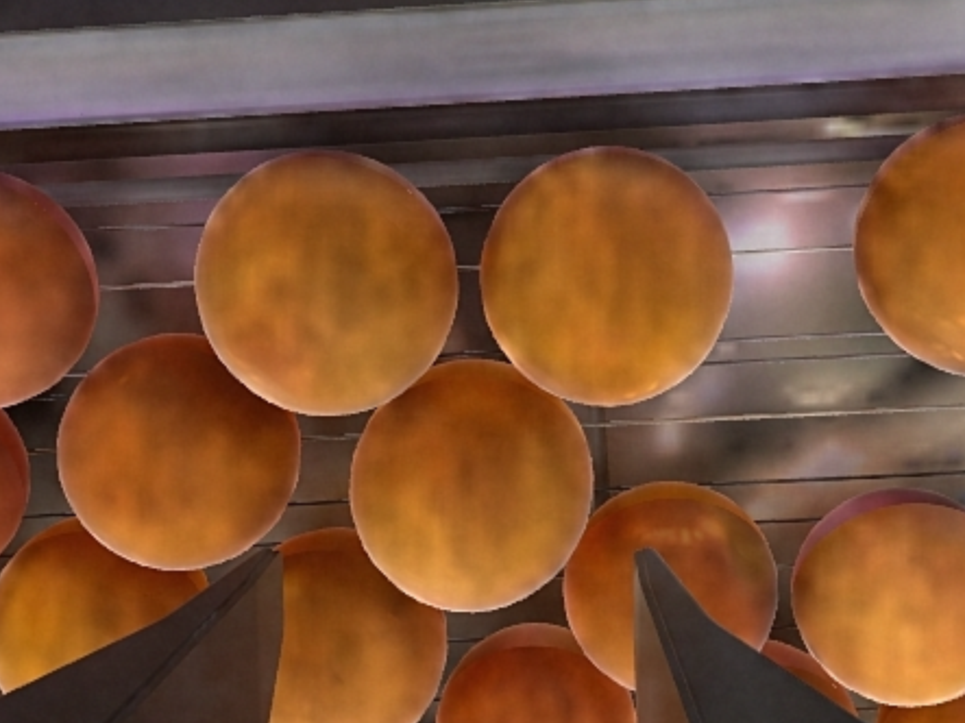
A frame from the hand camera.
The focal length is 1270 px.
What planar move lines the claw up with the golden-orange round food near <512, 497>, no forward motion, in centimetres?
Right 0.6 cm, up 0.8 cm

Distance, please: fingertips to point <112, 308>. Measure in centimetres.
9.4 cm

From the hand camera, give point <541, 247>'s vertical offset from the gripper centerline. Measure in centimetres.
Up 4.6 cm

